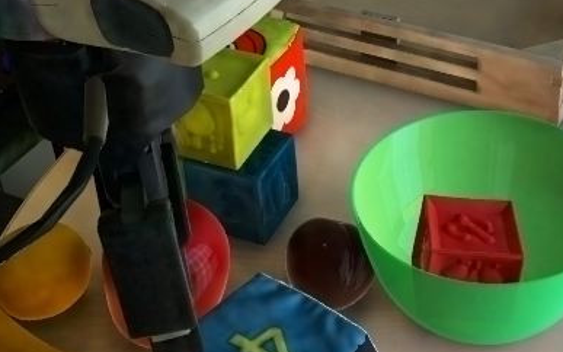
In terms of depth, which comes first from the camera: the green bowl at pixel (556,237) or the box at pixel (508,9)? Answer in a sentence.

The green bowl is the nearer one.

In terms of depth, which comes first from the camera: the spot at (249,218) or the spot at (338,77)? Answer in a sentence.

The spot at (249,218) is the nearer one.

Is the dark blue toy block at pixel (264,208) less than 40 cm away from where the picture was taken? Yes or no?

no

